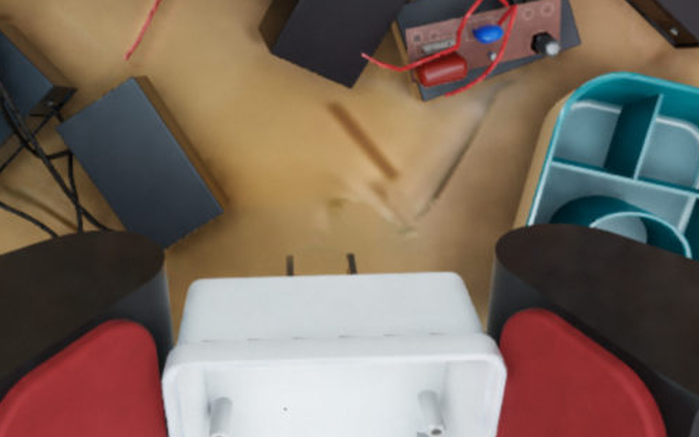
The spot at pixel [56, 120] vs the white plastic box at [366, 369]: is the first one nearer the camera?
No
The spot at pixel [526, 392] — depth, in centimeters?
10.8 centimeters
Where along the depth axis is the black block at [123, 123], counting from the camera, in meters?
0.204 meters
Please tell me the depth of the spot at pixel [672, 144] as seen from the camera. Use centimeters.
22.8 centimeters
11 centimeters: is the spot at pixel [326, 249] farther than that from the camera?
Yes
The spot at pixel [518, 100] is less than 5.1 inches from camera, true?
No
